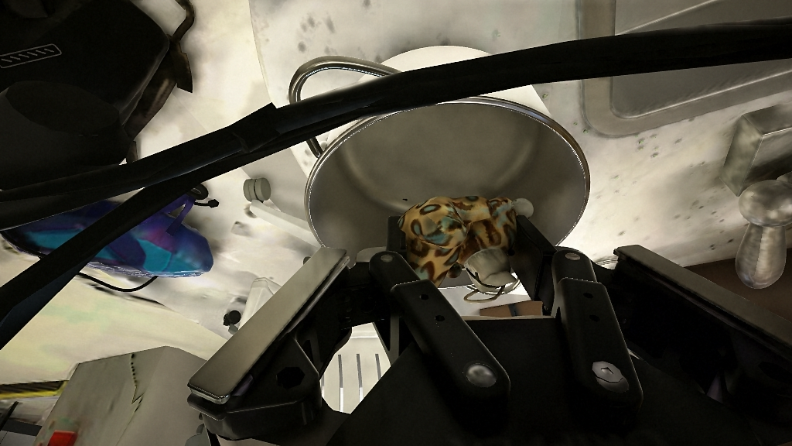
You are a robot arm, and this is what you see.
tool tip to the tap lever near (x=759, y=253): 0.181 m
